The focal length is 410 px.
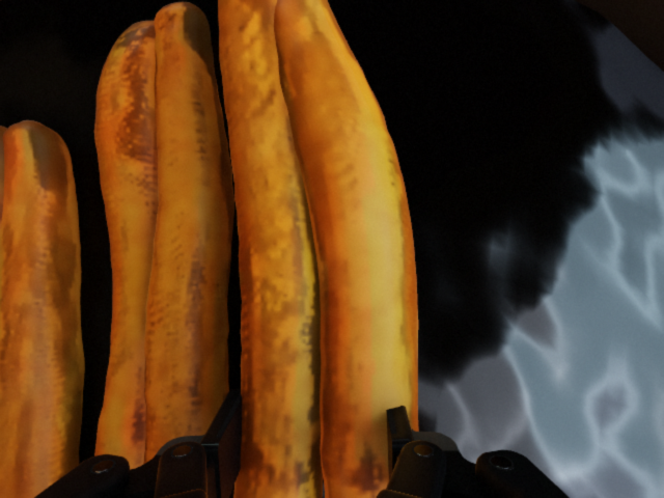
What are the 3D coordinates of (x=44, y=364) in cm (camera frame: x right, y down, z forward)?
(-12.7, 5.1, 18.1)

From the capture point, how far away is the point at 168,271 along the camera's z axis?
0.565ft

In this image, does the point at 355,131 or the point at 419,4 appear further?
the point at 419,4

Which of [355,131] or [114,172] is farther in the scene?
[114,172]

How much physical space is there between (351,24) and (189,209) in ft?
0.423

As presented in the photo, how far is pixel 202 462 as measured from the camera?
0.351 feet

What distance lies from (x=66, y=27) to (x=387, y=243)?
0.713 ft

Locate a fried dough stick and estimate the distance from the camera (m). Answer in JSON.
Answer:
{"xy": [168, 295], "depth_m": 0.171}

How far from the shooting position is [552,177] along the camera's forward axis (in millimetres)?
199

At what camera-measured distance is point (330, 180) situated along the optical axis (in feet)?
0.451

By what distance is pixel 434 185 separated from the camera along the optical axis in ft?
0.667

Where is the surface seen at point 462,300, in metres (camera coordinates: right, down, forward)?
(0.062, 0.025, 0.196)

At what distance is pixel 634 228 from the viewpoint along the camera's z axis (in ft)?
0.639

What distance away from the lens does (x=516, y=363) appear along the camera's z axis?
0.619 ft

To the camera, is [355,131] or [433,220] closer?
[355,131]

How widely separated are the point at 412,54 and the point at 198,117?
4.50 inches

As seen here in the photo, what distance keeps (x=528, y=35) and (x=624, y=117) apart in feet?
0.203

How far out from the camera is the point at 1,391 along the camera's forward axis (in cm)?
17.8
